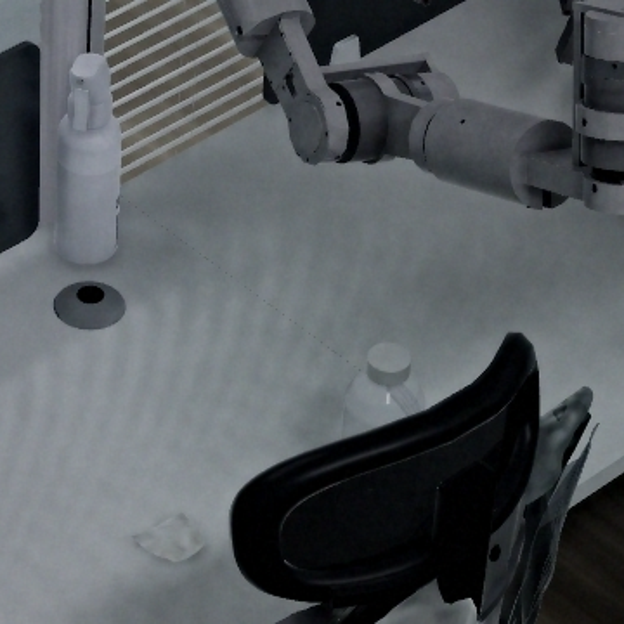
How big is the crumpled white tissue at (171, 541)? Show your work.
True span ≈ 4.8 cm
Edge pixels: (149, 552), (197, 529)
Span in the image = sqrt((197 - 149)^2 + (552 - 529)^2) = 53 px
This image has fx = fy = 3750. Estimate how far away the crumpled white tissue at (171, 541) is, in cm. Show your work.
Depth = focal length * true span / span in the image = 3750 * 4.8 / 53 = 339.6 cm
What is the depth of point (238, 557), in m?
2.938
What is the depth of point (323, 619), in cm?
302.7
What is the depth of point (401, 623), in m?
2.986
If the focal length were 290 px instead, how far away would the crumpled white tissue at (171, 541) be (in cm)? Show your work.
Depth = focal length * true span / span in the image = 290 * 4.8 / 53 = 26.3 cm
